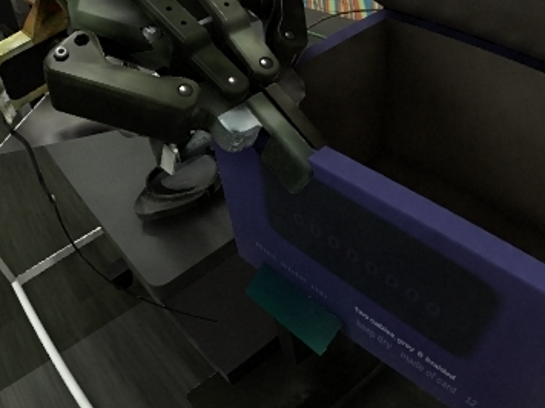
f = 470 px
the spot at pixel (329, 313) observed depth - 222 mm.
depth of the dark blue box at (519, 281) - 121 mm.
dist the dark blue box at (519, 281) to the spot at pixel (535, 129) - 131 mm.
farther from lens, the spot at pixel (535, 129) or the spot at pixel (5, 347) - The spot at pixel (5, 347).
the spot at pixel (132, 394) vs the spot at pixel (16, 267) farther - The spot at pixel (16, 267).
